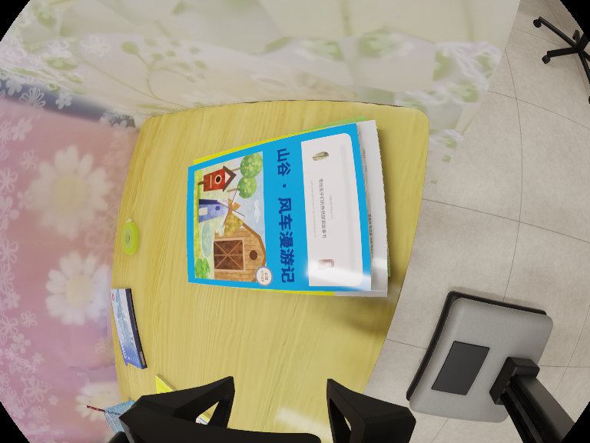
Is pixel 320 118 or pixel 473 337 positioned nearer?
pixel 320 118

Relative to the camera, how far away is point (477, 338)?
21.78 inches

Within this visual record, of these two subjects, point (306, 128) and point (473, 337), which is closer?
point (306, 128)

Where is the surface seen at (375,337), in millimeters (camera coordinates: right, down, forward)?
(85, 123, 223)

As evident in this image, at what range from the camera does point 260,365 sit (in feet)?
0.904

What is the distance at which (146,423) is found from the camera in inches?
1.93

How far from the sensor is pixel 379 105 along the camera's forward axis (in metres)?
0.243

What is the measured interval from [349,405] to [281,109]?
32.0 cm

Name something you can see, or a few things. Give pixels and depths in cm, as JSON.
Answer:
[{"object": "blue book", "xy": [246, 218], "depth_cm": 24.7}, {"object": "green tape roll", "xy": [127, 249], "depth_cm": 41.5}, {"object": "blue pencil box", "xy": [127, 327], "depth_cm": 40.0}]

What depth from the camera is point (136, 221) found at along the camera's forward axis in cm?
42.4

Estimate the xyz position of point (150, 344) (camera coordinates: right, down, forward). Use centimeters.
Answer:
(-29.9, 25.3, 38.3)

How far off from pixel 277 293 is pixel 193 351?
0.668ft

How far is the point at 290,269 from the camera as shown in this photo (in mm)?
222

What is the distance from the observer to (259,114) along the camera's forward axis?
31.2 centimetres

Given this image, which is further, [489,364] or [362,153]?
[489,364]

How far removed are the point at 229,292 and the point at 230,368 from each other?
4.69 inches

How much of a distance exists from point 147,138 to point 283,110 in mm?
349

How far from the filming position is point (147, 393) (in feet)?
1.288
